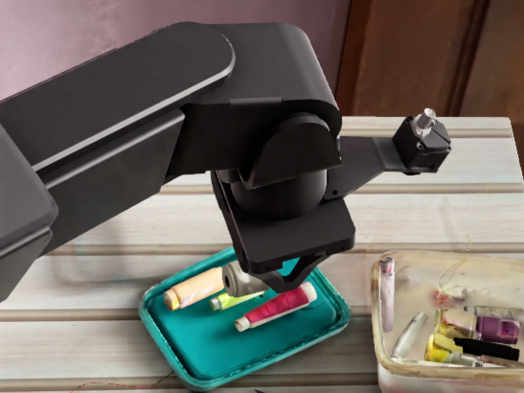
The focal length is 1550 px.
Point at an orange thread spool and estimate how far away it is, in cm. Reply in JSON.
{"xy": [207, 287], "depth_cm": 107.2}
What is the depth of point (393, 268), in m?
1.07
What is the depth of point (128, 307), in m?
1.08
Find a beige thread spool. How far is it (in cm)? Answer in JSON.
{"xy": [459, 324], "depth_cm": 107.7}
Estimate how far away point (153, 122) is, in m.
0.77
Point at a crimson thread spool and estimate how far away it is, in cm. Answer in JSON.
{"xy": [266, 313], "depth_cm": 106.5}
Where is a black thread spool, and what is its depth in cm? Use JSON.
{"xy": [511, 355], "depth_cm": 107.6}
